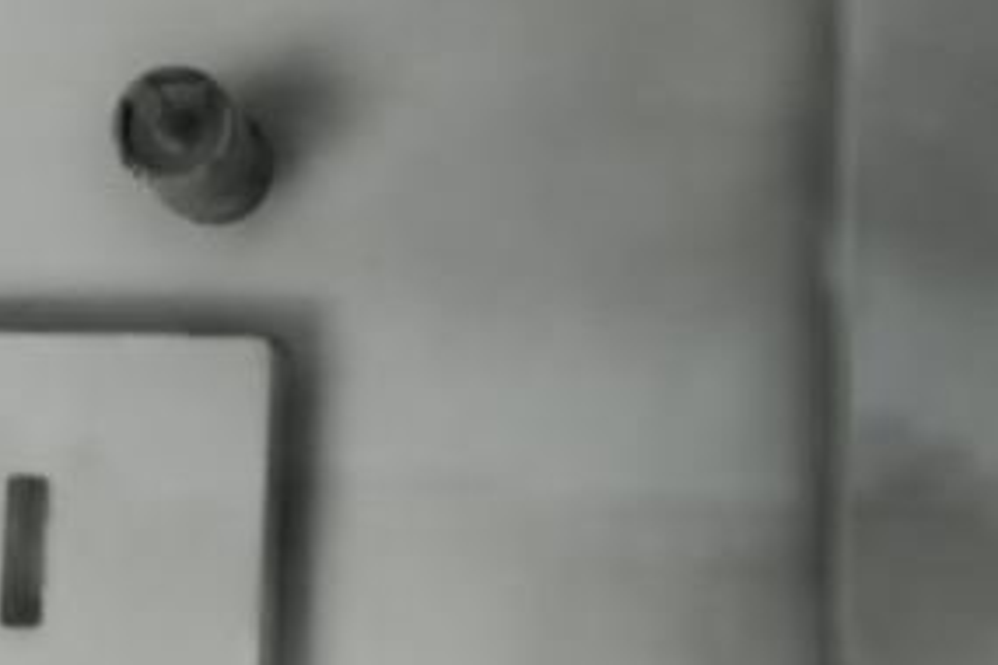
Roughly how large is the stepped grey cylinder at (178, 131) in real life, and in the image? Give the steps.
Real size ≈ 1.9 cm
Edge pixels: (131, 84), (255, 208)
Size in the image = √((255 - 131)² + (208 - 84)²) = 175 px
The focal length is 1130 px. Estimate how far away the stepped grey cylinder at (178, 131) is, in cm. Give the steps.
Depth = focal length × real size / size in the image = 1130 × 1.9 / 175 = 12.3 cm
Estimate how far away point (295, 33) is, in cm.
13.8
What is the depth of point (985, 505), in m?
0.120
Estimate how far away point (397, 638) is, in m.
0.134
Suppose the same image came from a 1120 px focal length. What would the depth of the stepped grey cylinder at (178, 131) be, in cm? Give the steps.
Depth = focal length × real size / size in the image = 1120 × 1.9 / 175 = 12.2 cm
